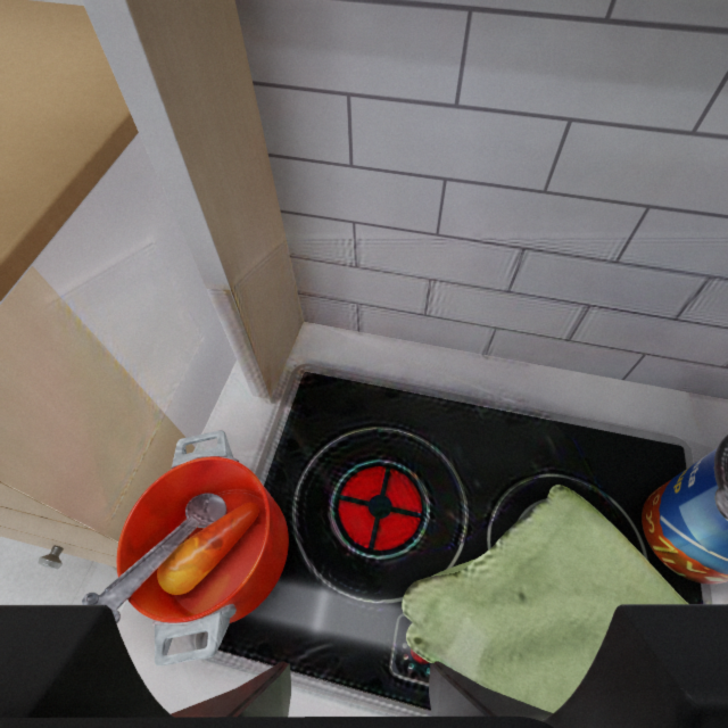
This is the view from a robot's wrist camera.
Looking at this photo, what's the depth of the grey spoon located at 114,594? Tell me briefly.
Close to 0.236 m.
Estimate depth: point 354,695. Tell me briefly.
Approximately 0.249 m.
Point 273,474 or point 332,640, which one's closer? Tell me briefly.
point 332,640
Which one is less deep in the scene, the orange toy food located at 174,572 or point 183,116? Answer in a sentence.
The nearer one is point 183,116.
